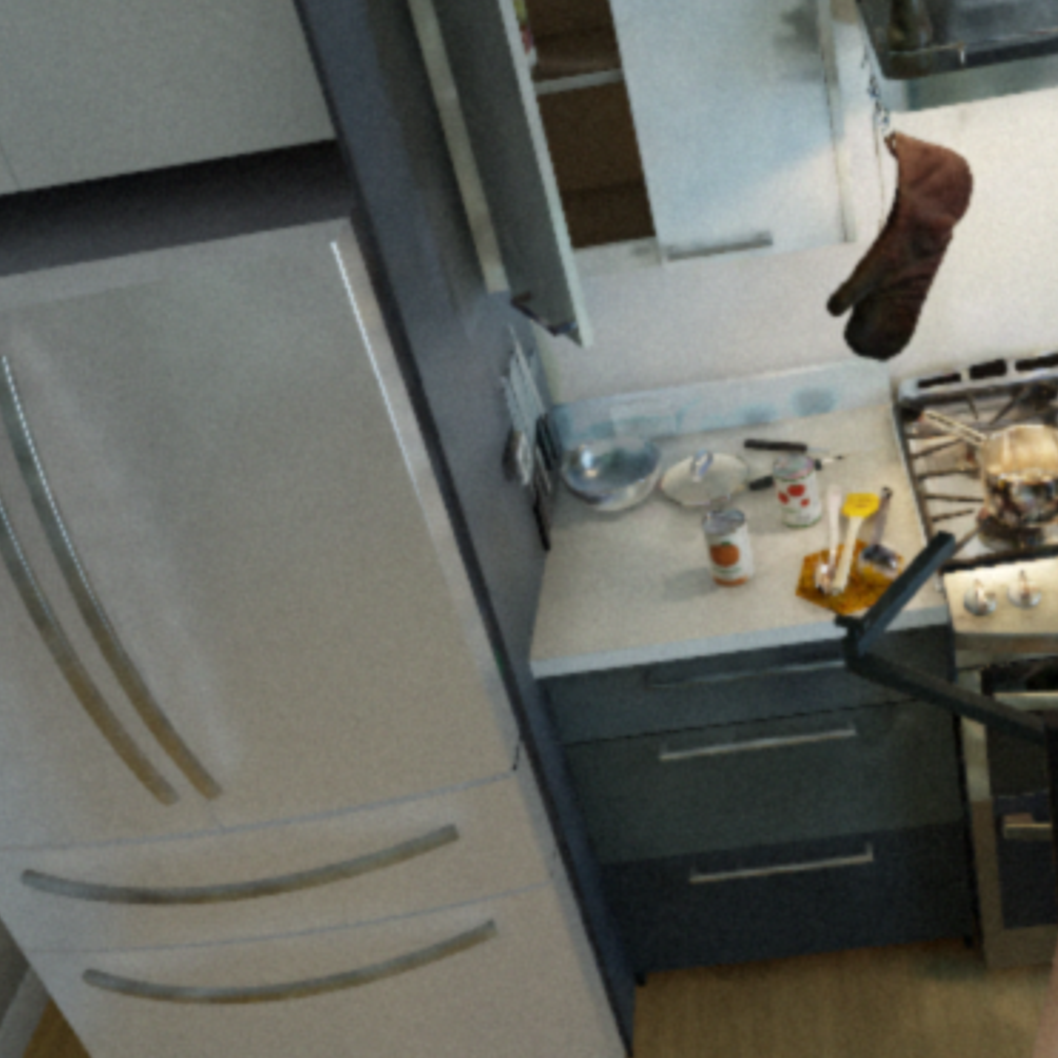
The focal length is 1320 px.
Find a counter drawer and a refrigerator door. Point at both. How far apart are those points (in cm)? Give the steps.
Counter drawer: pixel (814, 788), depth: about 232.5 cm
Refrigerator door: pixel (258, 520), depth: about 174.5 cm
Offset across the image: about 95.1 cm
Depth offset = 232.5 - 174.5 = 58.0 cm
Distance = sqrt(offset across the image^2 + depth offset^2) = sqrt(95.1^2 + 58.0^2) = 111.4 cm
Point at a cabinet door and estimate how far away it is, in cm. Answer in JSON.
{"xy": [477, 32], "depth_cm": 183.5}
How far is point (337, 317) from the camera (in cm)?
162.6
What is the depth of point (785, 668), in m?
2.15
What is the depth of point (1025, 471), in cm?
227.4
